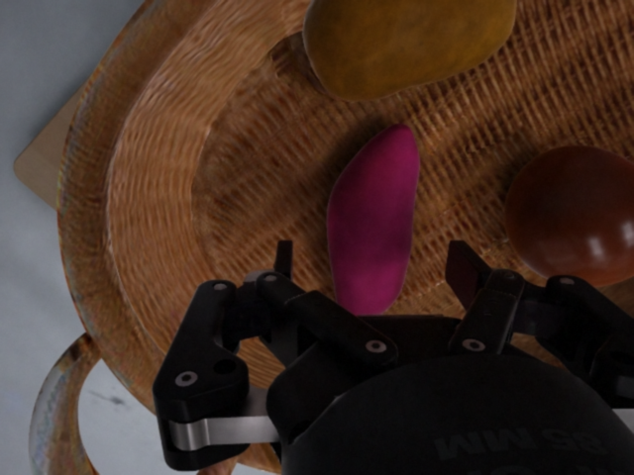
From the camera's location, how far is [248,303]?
152 millimetres

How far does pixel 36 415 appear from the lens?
17.0 centimetres

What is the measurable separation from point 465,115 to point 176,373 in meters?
0.188

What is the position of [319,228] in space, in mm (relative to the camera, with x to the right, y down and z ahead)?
(1, -5, 242)

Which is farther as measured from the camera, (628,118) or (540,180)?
(628,118)

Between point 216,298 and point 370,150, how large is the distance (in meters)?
0.105

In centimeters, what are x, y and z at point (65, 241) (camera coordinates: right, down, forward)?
(-10.4, 0.2, 17.2)

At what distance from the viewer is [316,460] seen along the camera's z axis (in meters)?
0.074

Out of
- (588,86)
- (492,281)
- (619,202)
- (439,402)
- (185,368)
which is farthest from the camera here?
(588,86)

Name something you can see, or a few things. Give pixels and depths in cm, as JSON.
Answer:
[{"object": "magenta sweet potato", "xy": [379, 263], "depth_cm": 21.3}]

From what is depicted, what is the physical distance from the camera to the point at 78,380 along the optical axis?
18.2 centimetres

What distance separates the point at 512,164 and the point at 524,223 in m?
0.044

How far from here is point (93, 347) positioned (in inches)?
7.50

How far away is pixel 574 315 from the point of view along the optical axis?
15.9cm

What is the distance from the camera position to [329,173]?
23.0cm

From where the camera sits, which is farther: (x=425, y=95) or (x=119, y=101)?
(x=425, y=95)

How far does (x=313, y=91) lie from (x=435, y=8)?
0.248 ft

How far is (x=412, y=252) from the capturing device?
25.0 cm
